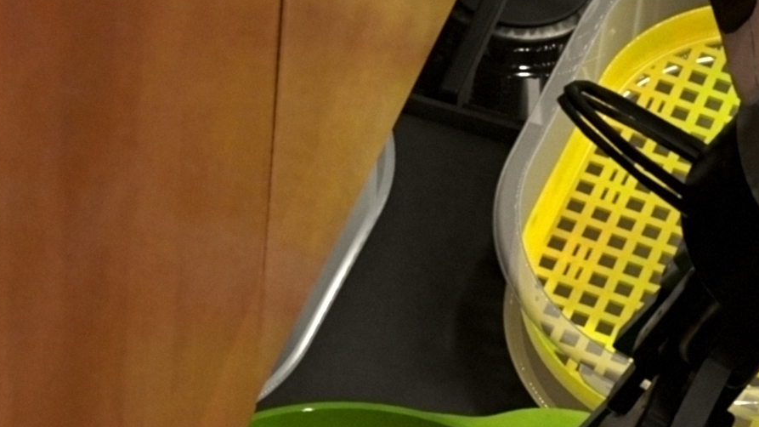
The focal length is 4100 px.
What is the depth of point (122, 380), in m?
0.91
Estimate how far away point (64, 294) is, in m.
0.83
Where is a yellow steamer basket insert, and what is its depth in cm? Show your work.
Position in the image: (548, 220)
Endpoints: (538, 200), (649, 278)
Size in pixels = sqrt((649 - 538)**2 + (278 - 200)**2) = 136 px
Physical size ~ 5.4 cm
Distance from the camera = focal length * physical size / size in pixels = 4100 * 5.4 / 136 = 162.8 cm
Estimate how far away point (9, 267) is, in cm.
78.6
